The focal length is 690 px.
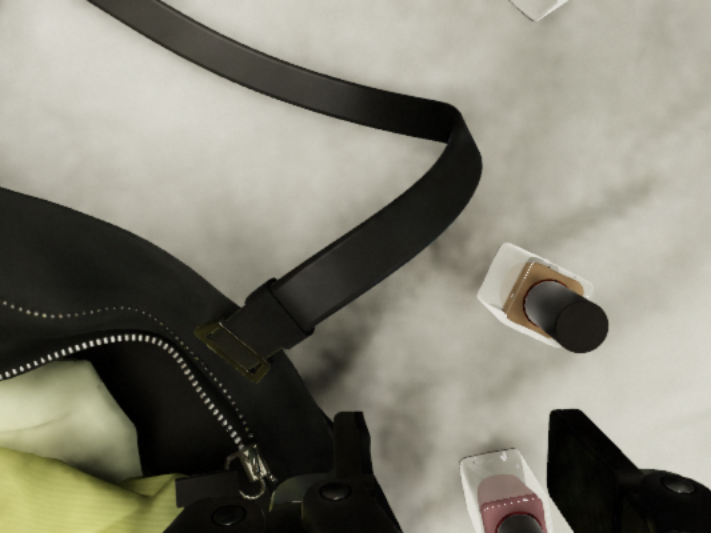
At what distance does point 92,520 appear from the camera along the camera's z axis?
24.1 cm

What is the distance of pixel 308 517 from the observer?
4.50 inches

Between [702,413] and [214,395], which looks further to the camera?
[702,413]

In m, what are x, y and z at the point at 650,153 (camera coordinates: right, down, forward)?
(0.121, -0.046, 0.290)

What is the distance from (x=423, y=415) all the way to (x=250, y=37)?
17.7 cm

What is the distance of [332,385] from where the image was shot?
0.985 feet

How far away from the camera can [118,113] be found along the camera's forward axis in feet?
0.914

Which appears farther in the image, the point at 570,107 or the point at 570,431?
the point at 570,107

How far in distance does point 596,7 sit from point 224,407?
21.2 cm

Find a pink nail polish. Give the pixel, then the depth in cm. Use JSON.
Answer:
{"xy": [492, 491], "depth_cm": 27.4}

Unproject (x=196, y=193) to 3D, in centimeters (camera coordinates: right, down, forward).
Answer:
(-6.7, -3.0, 28.9)

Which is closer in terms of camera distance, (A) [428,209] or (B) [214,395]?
(A) [428,209]

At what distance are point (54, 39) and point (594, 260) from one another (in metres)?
0.240

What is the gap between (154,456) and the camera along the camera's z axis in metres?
0.290

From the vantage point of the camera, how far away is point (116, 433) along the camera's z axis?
25.3 centimetres

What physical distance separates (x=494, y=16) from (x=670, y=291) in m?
0.137

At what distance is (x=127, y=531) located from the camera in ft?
0.764

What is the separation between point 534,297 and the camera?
0.799 ft
